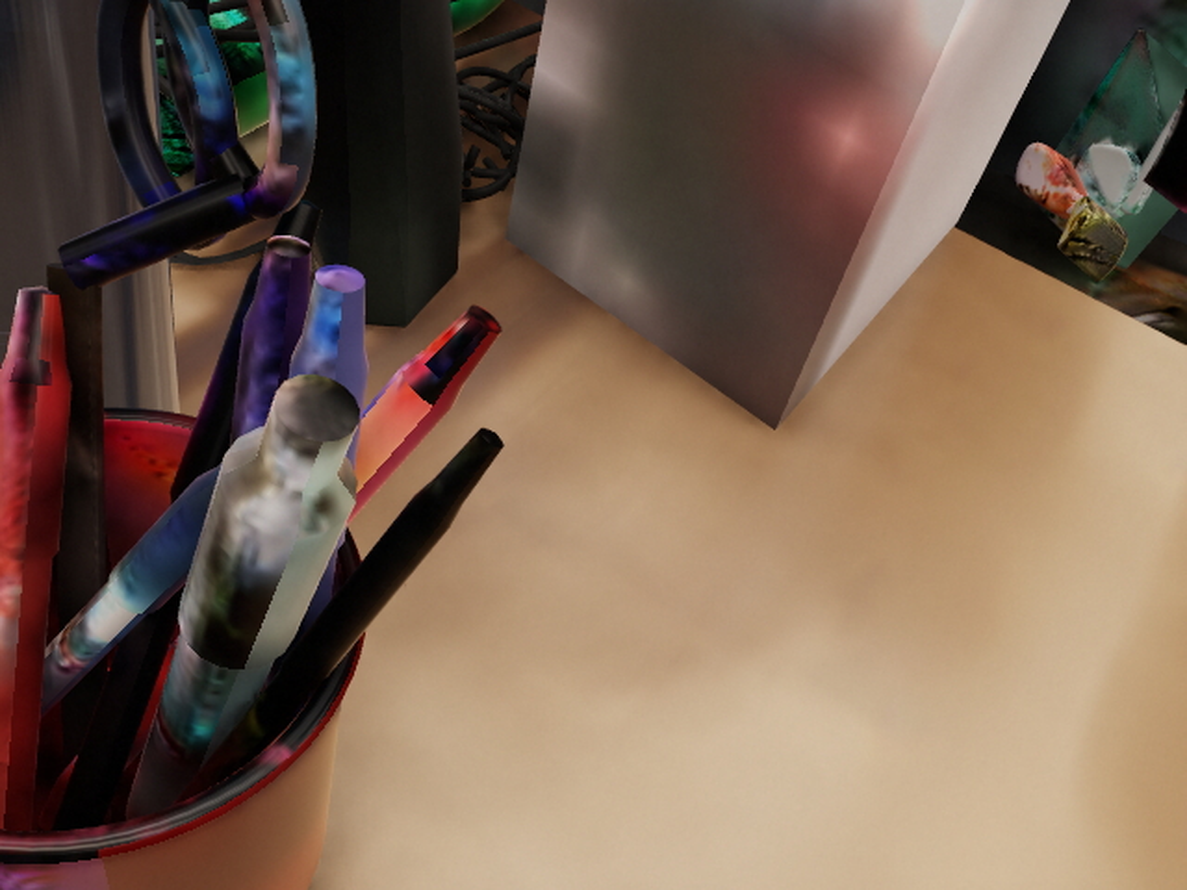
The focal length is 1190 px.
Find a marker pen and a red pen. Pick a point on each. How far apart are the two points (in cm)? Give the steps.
Marker pen: pixel (275, 466), depth ≈ 14.6 cm
Red pen: pixel (436, 373), depth ≈ 18.5 cm
Gap in the image plane ≈ 2.0 cm
Depth gap = 18.5 - 14.6 = 3.9 cm
Distance = √(gap in the image plane² + depth gap²) = √(2.0² + 3.9²) = 4.4 cm
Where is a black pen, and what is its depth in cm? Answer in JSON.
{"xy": [371, 583], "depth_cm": 17.8}
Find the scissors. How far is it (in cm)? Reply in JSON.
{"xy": [190, 34], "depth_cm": 18.9}
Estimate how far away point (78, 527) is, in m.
0.216
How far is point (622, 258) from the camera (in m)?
0.376
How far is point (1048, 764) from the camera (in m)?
0.303
